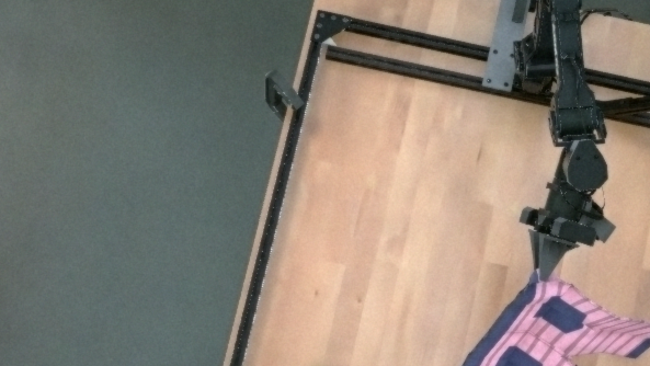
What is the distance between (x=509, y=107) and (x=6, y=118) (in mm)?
1373

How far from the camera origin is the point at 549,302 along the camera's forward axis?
3.834 meters

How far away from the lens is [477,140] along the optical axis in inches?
164.01

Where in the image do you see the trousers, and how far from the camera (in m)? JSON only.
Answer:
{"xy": [549, 308], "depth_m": 3.857}

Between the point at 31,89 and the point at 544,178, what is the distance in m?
1.441

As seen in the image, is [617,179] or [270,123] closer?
[617,179]

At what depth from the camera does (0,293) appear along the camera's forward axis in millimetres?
5019

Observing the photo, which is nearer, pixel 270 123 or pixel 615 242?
pixel 615 242

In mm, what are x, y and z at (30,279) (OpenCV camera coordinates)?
(-596, 196, 5031)

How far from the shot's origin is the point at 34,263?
5.044 m

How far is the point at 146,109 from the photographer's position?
517.3 cm

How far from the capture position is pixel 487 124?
4.177 m

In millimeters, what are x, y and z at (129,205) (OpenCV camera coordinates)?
(-400, 46, 5094)

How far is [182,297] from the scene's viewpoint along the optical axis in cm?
502.3

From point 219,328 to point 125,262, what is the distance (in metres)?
0.238

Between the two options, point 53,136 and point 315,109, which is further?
point 53,136

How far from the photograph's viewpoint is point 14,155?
201.94 inches

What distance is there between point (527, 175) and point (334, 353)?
0.450m
